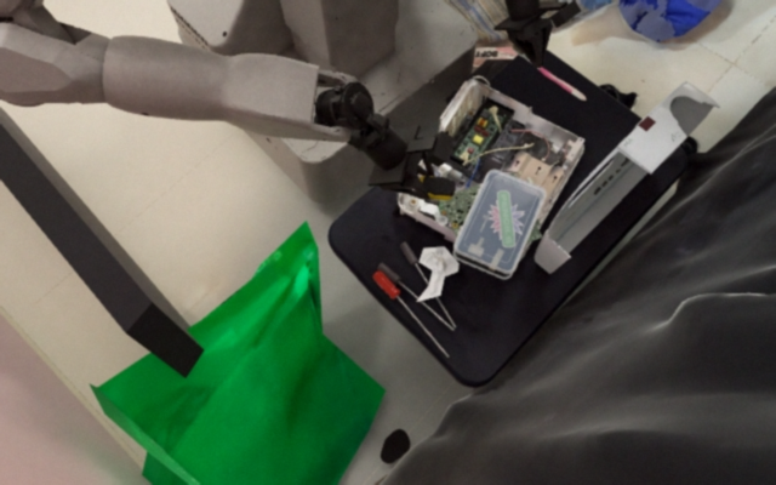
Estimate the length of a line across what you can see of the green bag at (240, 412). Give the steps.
True span ≈ 44.1 cm
Edge pixels: (149, 481), (333, 343)
Apparent span = sqrt((333 - 149)^2 + (481 - 343)^2) = 230 px
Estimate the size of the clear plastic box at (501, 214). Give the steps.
True span ≈ 17.3 cm
Edge pixels: (478, 270), (517, 177)
Apparent span = sqrt((517 - 478)^2 + (270 - 177)^2) = 101 px
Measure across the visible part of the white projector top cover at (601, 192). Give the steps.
True span ≈ 37.5 cm
Edge pixels: (534, 259), (702, 92)
Apparent span = sqrt((702 - 534)^2 + (259 - 92)^2) = 237 px
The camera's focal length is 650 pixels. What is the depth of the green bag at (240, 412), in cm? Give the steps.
Distance = focal length * true span / apparent span = 650 * 44.1 / 230 = 124.6 cm
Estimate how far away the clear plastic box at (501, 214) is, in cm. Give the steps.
Distance = focal length * true span / apparent span = 650 * 17.3 / 101 = 111.3 cm
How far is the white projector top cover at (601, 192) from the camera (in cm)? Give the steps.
Distance = focal length * true span / apparent span = 650 * 37.5 / 237 = 102.8 cm
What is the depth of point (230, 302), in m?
1.24
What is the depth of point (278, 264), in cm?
126.3
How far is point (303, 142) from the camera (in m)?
1.33
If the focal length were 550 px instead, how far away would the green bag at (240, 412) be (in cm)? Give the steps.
Distance = focal length * true span / apparent span = 550 * 44.1 / 230 = 105.5 cm
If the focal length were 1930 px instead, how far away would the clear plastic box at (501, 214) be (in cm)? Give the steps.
Distance = focal length * true span / apparent span = 1930 * 17.3 / 101 = 330.6 cm
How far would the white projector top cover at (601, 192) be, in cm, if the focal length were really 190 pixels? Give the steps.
Distance = focal length * true span / apparent span = 190 * 37.5 / 237 = 30.1 cm
